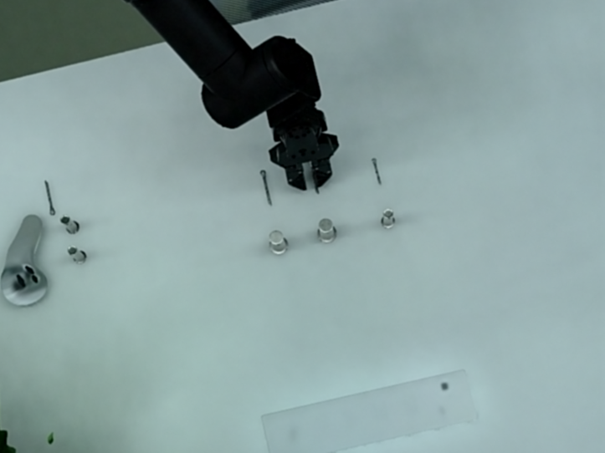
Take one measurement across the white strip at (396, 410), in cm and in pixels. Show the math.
Actual size: about 29.0 cm
Opposite edges: (267, 440), (470, 394)
Apparent size = sqrt((470 - 267)^2 + (440 - 394)^2) = 208 px
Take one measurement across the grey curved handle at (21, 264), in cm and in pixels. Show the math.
Actual size: about 11.0 cm
Opposite edges: (19, 228), (25, 305)
Apparent size = sqrt((25 - 19)^2 + (305 - 228)^2) = 77 px
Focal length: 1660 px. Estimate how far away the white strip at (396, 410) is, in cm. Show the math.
Depth = focal length * actual size / apparent size = 1660 * 29.0 / 208 = 231.4 cm
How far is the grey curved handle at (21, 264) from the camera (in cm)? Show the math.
Depth = focal length * actual size / apparent size = 1660 * 11.0 / 77 = 237.1 cm
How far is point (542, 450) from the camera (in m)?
2.266
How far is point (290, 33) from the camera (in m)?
2.449
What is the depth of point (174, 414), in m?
2.335
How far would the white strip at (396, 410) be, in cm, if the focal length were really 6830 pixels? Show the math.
Depth = focal length * actual size / apparent size = 6830 * 29.0 / 208 = 952.3 cm
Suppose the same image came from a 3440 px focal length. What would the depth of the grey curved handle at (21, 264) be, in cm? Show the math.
Depth = focal length * actual size / apparent size = 3440 * 11.0 / 77 = 491.4 cm
